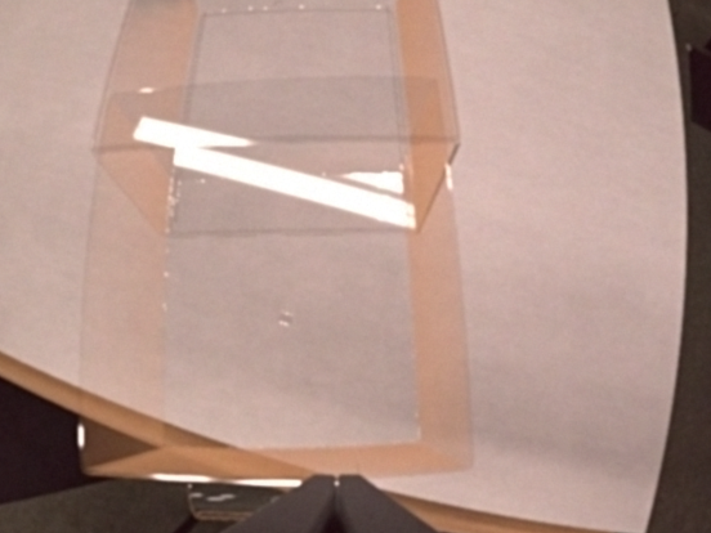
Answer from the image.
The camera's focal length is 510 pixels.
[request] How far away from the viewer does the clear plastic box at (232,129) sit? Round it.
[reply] 20 cm
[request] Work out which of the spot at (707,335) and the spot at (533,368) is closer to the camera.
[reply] the spot at (533,368)
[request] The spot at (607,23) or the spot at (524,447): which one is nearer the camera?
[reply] the spot at (524,447)
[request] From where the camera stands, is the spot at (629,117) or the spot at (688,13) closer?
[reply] the spot at (629,117)
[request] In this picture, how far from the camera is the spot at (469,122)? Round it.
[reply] 33 cm
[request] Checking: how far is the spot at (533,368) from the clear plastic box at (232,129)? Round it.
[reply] 21 cm
